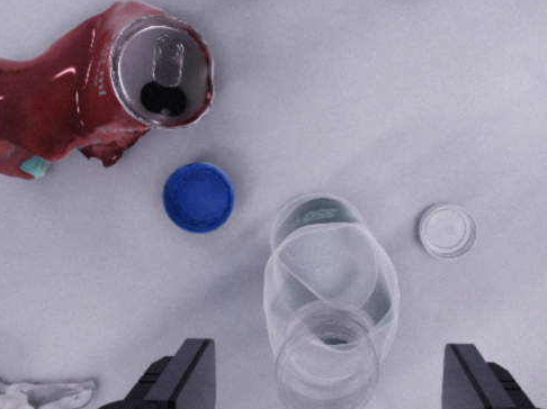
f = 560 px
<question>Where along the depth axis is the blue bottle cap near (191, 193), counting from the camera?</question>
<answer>0.322 m</answer>
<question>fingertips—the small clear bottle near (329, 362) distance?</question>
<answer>0.069 m</answer>
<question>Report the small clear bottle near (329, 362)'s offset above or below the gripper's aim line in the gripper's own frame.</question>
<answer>down: 0.025 m</answer>
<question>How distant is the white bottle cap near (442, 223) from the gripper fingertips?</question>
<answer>0.191 m</answer>
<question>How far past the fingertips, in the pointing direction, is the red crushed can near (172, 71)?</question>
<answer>0.140 m</answer>
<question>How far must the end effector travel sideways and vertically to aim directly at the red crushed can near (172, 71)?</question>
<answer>left: 0.076 m, then up: 0.093 m</answer>
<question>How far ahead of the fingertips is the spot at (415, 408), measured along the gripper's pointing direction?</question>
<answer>0.182 m</answer>
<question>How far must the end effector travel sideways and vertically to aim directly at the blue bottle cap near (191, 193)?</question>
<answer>left: 0.080 m, then up: 0.028 m</answer>
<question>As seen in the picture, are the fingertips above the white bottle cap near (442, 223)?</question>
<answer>no</answer>
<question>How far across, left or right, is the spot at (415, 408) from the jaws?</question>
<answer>right: 0.054 m</answer>
